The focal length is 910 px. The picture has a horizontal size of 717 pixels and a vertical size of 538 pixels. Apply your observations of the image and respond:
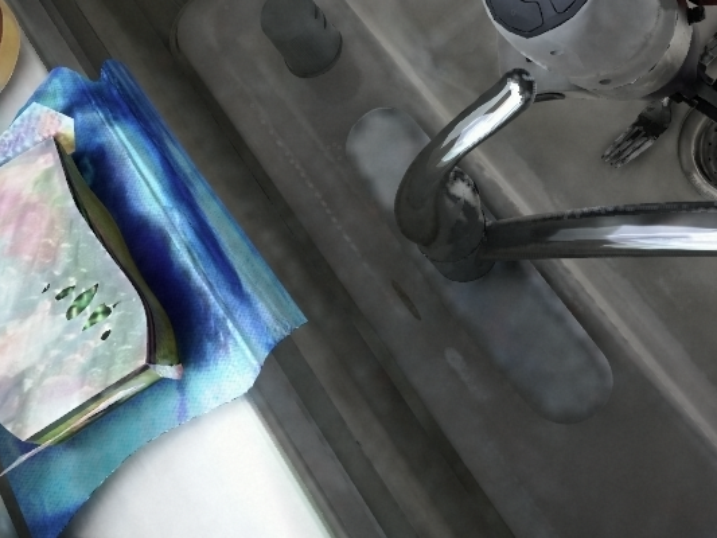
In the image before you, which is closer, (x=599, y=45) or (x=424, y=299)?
(x=599, y=45)

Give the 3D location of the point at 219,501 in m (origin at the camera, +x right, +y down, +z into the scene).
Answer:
(-0.051, 0.085, 0.336)

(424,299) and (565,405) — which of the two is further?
(424,299)

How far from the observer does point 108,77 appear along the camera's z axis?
40.7cm

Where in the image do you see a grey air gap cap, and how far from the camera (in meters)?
(307, 50), 0.641 meters

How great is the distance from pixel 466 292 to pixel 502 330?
0.034 meters

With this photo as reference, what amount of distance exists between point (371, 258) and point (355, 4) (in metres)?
0.231

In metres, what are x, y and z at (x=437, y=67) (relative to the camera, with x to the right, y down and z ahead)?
(0.073, -0.185, 0.839)

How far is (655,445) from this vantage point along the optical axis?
0.532m

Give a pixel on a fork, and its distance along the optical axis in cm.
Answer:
(650, 117), 78.0 cm

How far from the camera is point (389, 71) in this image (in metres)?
0.655

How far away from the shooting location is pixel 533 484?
21.35 inches

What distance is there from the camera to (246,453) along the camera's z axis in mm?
337

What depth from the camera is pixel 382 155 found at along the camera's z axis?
624mm

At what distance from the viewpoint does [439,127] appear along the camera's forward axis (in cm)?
63.3

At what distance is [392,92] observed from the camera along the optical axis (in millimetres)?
649

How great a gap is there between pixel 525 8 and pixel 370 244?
0.670 ft

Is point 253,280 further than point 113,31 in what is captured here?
No

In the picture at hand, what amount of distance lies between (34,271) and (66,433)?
65 millimetres

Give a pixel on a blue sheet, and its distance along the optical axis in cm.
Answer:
(176, 233), 36.7 cm
